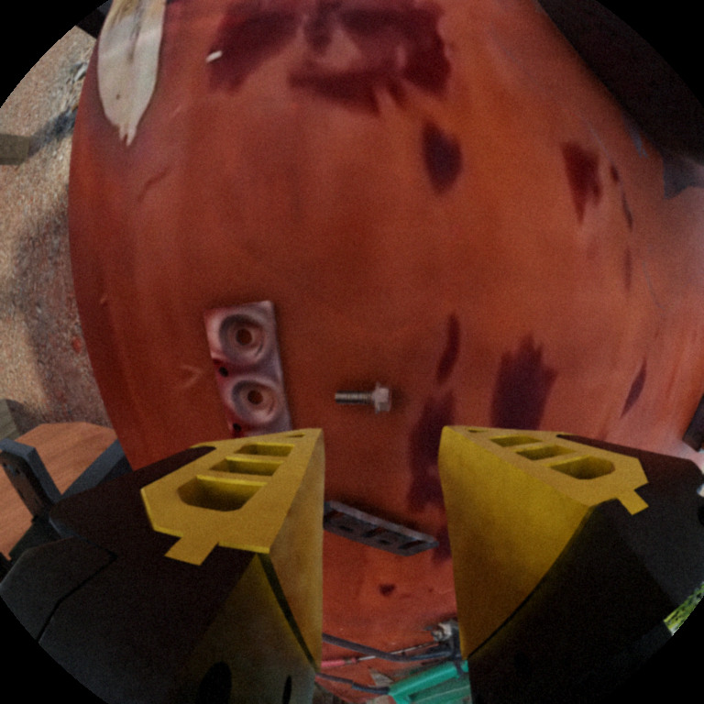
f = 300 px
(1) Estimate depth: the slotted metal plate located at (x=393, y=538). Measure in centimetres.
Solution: 13.7 cm
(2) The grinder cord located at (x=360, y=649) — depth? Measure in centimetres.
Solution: 15.9 cm
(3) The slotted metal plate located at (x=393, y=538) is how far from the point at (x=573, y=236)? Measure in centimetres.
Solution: 17.5 cm
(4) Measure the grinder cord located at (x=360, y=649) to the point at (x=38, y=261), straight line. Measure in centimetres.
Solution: 172.1 cm
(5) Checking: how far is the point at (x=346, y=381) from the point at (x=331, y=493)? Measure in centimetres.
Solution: 6.3 cm
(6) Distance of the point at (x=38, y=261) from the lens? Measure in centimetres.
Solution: 76.0 cm
